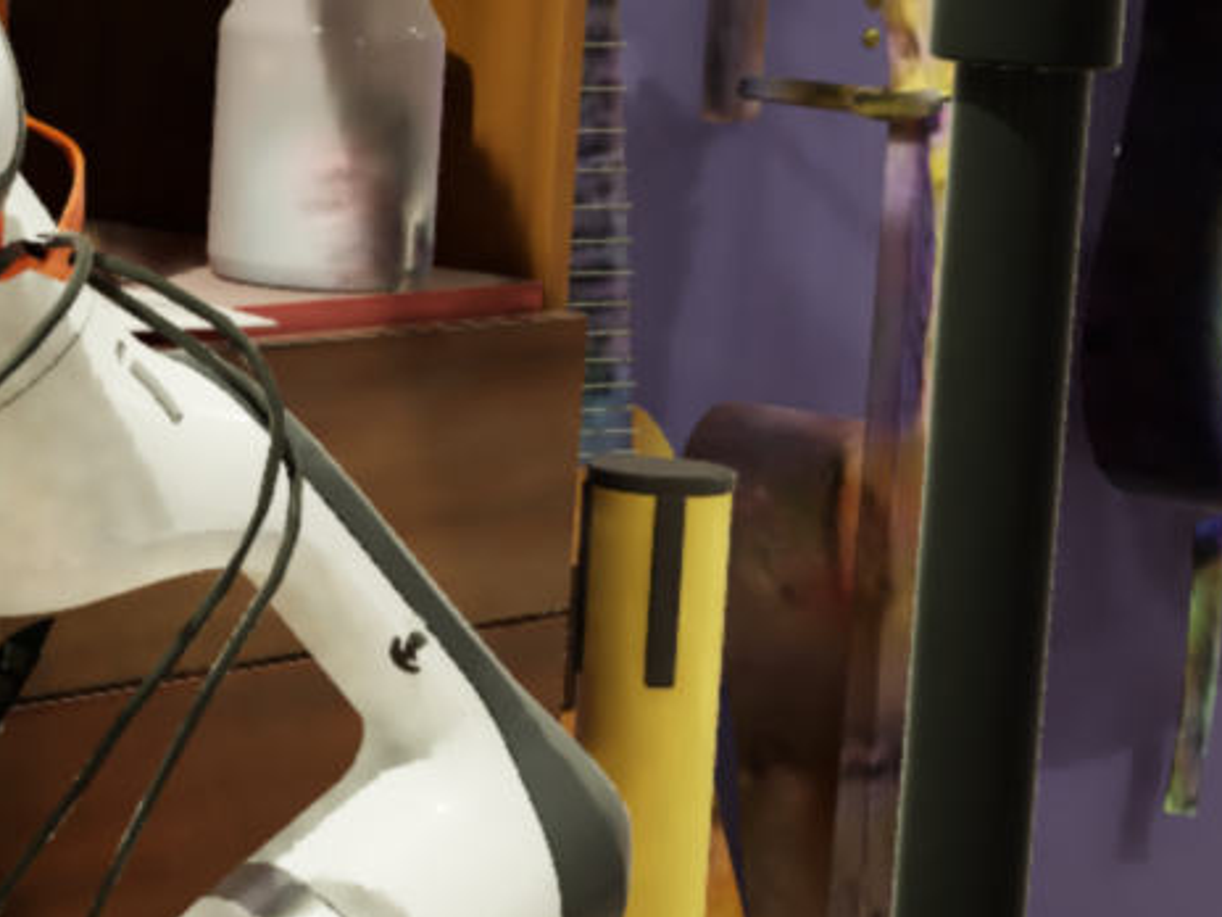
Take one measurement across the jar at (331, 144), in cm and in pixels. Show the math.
Real size ≈ 8.8 cm
Edge pixels: (213, 138), (439, 150)
Size in the image = sqrt((439 - 213)^2 + (150 - 138)^2) = 226 px
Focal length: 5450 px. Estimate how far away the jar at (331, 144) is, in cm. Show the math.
Depth = focal length * real size / size in the image = 5450 * 8.8 / 226 = 212.2 cm
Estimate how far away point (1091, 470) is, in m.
3.376
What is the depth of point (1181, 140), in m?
3.227
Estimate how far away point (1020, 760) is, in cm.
120.1
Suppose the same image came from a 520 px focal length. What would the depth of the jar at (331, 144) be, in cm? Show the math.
Depth = focal length * real size / size in the image = 520 * 8.8 / 226 = 20.2 cm
